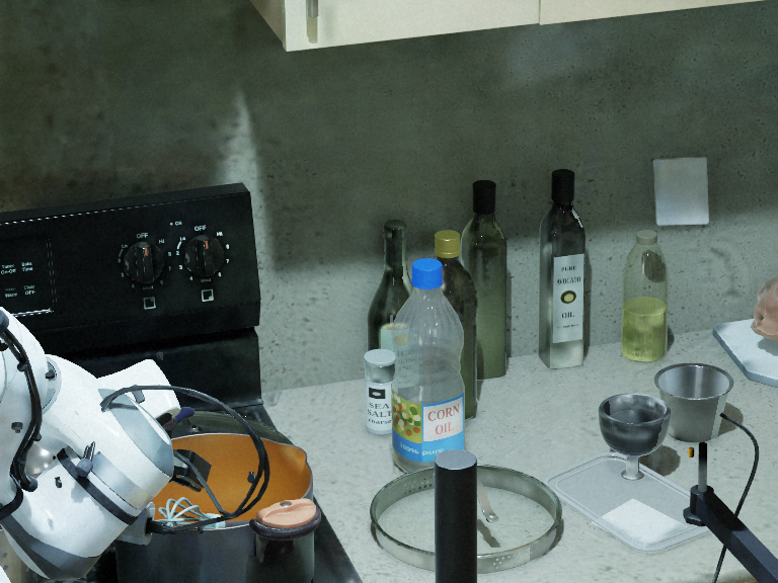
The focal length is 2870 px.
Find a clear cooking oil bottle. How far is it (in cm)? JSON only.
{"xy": [426, 341], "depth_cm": 347.2}
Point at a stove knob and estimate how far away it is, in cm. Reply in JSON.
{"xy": [205, 262], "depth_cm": 350.9}
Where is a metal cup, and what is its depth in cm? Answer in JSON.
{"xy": [680, 385], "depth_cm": 367.7}
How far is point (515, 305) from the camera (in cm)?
383.3
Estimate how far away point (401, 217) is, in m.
3.732
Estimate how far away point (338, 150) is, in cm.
366.8
